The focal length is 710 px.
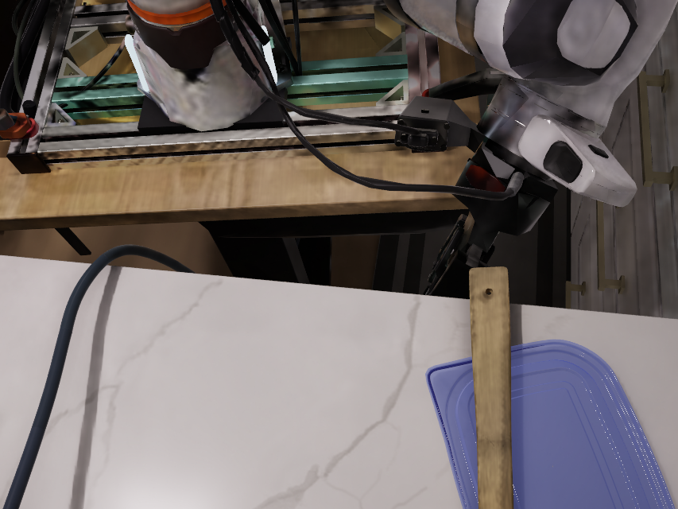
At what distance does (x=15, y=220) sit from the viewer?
840 millimetres

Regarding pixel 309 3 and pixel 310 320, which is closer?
pixel 310 320

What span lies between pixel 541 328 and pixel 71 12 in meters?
0.77

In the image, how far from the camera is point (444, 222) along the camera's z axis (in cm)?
85.5

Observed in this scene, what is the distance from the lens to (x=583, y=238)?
50.40 inches

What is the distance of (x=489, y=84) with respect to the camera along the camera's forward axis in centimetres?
75.3

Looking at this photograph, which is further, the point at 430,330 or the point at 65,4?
the point at 65,4

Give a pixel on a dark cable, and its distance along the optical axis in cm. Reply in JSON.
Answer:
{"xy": [24, 468], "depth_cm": 42.8}

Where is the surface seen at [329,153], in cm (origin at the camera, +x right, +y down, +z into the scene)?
(-1.1, -11.7, 82.8)

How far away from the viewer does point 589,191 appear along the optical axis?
49.6 centimetres

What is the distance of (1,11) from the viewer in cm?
166.8

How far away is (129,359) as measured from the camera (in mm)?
513

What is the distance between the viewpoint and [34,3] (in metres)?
1.02

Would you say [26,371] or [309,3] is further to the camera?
[309,3]

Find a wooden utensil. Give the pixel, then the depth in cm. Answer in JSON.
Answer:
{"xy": [497, 460], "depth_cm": 43.3}

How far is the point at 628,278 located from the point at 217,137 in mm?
540

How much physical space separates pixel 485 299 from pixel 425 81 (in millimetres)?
418

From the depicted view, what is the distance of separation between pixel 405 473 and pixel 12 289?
0.33 m

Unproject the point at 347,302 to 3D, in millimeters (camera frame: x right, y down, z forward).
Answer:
(6, 35, 517)
